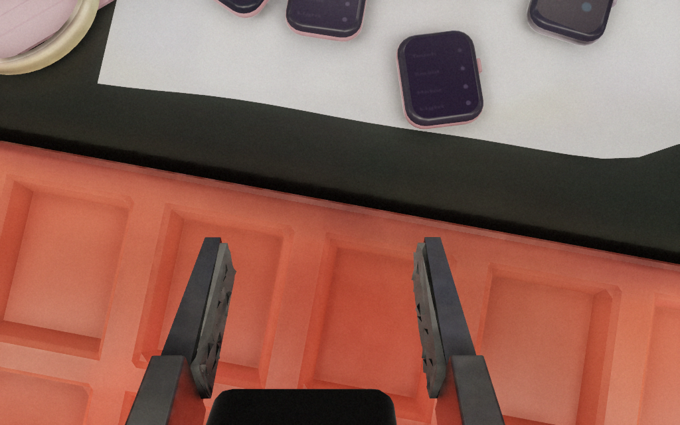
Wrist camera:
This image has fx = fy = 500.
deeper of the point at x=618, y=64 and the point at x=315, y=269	point at x=618, y=64
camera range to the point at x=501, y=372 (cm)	21.9
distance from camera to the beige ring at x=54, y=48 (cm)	24.0
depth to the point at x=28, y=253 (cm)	22.4
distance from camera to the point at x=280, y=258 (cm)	22.2
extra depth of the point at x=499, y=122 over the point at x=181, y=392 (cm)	14.1
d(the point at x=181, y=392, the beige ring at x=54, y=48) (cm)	20.6
